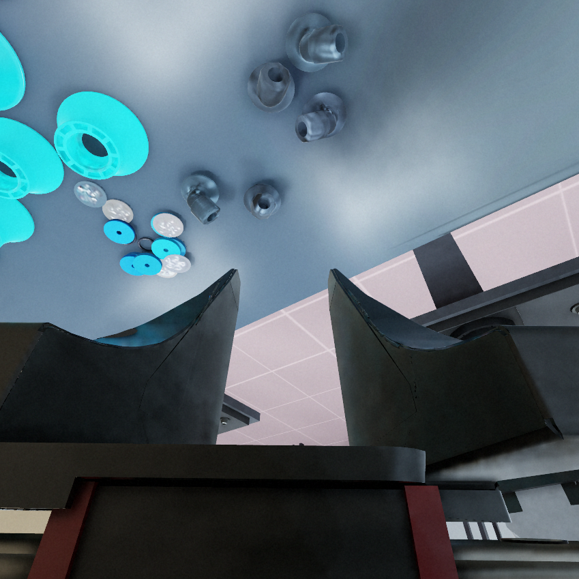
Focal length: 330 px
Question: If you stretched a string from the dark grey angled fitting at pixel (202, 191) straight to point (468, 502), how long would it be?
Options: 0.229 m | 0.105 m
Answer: 0.229 m

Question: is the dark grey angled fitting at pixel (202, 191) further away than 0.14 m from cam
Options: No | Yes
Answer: Yes

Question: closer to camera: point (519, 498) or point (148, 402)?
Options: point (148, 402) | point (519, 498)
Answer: point (148, 402)

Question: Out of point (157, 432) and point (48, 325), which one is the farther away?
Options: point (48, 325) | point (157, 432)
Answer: point (157, 432)

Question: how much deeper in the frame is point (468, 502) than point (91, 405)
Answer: 0.025 m

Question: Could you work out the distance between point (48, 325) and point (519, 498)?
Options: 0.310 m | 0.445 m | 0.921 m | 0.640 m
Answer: 0.310 m

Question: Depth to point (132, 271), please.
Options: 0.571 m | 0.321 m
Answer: 0.321 m

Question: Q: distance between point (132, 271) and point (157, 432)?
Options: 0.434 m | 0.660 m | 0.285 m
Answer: 0.285 m

